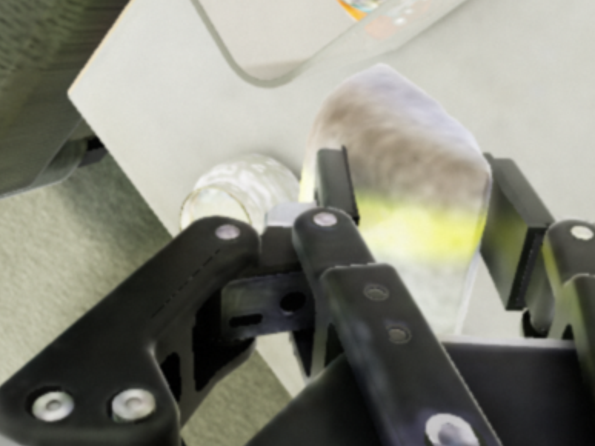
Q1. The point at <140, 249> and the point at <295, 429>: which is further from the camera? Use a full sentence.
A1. Of the two, the point at <140, 249> and the point at <295, 429>, the farther is the point at <140, 249>.

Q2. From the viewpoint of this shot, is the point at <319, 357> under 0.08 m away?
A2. no

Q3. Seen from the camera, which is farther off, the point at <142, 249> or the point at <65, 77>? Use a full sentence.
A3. In this photo, of the point at <142, 249> and the point at <65, 77>, the more distant one is the point at <142, 249>.

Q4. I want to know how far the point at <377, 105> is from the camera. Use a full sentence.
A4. Measured from the camera, the point at <377, 105> is 0.175 m away.

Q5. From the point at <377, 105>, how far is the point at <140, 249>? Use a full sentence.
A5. Taking depth into account, the point at <377, 105> and the point at <140, 249> are 1.050 m apart.

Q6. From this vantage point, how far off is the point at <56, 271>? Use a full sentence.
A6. The point at <56, 271> appears at a camera distance of 1.303 m.

